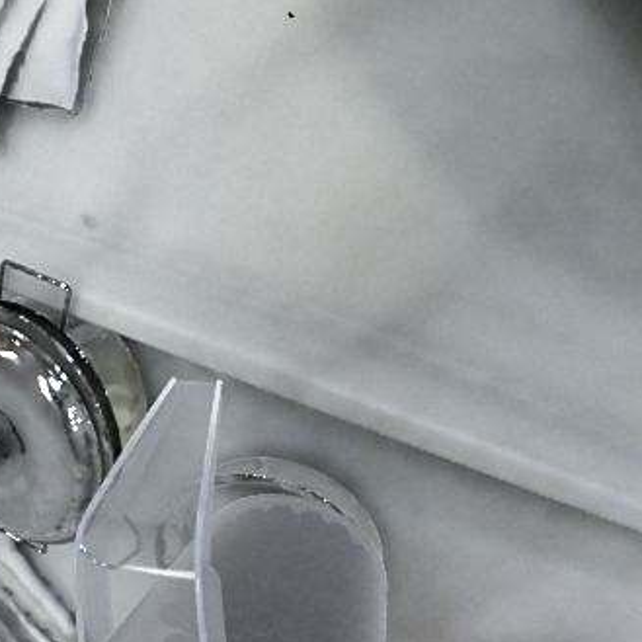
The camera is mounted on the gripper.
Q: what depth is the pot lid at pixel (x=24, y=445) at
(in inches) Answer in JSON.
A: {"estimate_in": 7.8}
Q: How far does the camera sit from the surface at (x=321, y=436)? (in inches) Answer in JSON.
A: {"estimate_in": 9.1}
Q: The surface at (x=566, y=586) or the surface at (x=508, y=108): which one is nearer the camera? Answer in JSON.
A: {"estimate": "surface at (x=508, y=108)"}
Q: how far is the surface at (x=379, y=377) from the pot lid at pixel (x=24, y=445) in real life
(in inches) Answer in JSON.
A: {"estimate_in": 5.1}
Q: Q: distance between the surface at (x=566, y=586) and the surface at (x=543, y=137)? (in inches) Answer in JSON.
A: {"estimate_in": 7.1}
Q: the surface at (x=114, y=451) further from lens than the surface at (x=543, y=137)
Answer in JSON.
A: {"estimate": true}
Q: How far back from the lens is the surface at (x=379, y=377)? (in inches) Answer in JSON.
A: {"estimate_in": 7.7}
